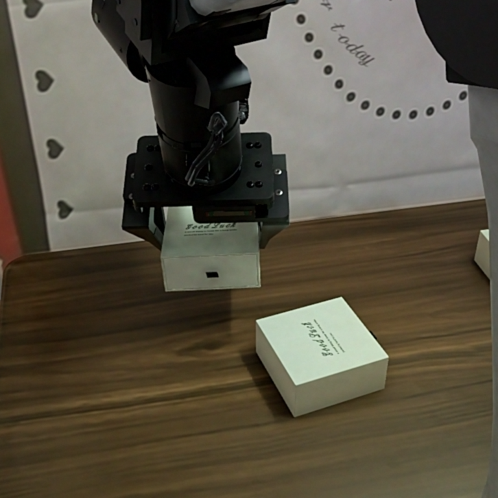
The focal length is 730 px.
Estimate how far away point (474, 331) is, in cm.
62.9
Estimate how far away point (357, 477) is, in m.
0.509
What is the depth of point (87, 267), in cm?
70.9
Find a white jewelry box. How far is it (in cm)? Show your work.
Pixel: (311, 373)
Endpoints: (267, 371), (376, 336)
Size in pixels = √((376 - 267)² + (371 - 336)²) = 114 px
Real size ≈ 8.9 cm
Distance = focal length × real size / size in pixels = 730 × 8.9 / 114 = 57.0 cm
